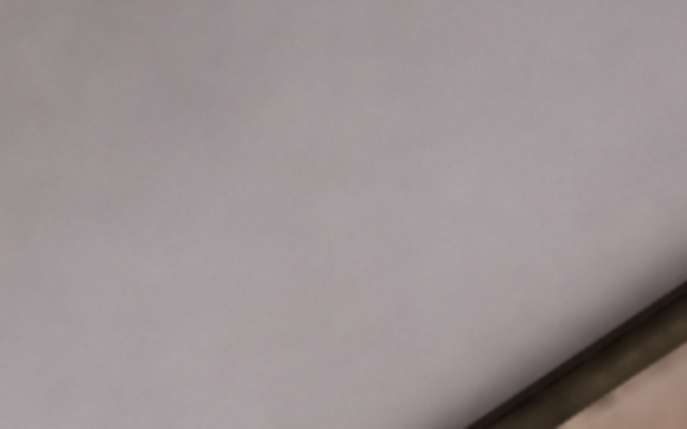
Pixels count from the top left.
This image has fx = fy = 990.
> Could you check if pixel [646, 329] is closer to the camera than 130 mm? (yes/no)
no
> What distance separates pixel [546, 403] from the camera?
Roughly 226 mm.
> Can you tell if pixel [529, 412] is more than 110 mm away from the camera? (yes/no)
yes
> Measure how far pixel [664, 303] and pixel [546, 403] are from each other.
Roughly 34 mm in a straight line.
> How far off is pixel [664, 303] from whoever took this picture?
229 mm, roughly.
